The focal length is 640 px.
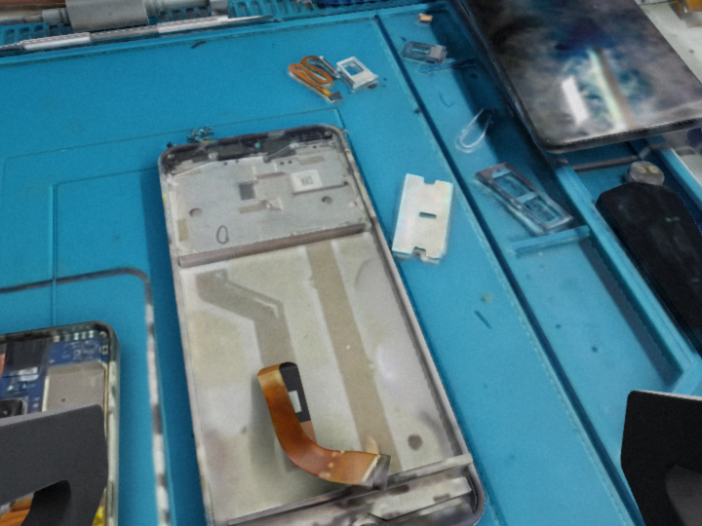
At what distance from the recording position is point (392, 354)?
8.10 inches

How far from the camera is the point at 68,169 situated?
258 millimetres

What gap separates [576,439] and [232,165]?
16.1 centimetres

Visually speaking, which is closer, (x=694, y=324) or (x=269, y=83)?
(x=694, y=324)

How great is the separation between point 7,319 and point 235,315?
78mm

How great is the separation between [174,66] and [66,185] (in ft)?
0.275

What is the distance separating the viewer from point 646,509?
10.1 centimetres

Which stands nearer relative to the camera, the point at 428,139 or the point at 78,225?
the point at 78,225

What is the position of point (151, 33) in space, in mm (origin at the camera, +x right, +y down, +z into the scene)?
(-98, -112, 312)

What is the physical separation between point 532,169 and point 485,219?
0.131 ft

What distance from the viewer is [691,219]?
24.0 cm

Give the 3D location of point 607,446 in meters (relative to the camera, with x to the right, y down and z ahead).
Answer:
(0.079, 0.056, 0.196)

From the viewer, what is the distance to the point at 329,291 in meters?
0.220

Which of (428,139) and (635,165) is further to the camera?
(428,139)

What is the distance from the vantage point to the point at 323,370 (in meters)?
0.201

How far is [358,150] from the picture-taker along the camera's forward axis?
0.271 m

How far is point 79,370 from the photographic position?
0.195 m
